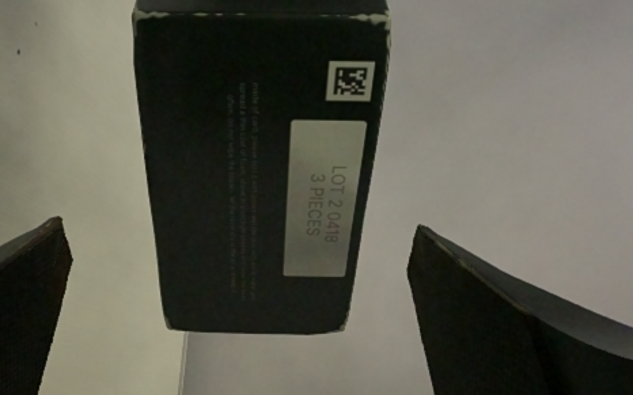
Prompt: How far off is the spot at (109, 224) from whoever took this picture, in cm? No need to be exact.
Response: 50 centimetres

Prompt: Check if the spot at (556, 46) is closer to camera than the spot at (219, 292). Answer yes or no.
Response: No

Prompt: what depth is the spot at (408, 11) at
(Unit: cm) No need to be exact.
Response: 81 centimetres

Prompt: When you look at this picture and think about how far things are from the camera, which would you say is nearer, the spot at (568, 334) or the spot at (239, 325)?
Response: The spot at (568, 334)

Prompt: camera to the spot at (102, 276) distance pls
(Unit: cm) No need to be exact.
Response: 48 centimetres

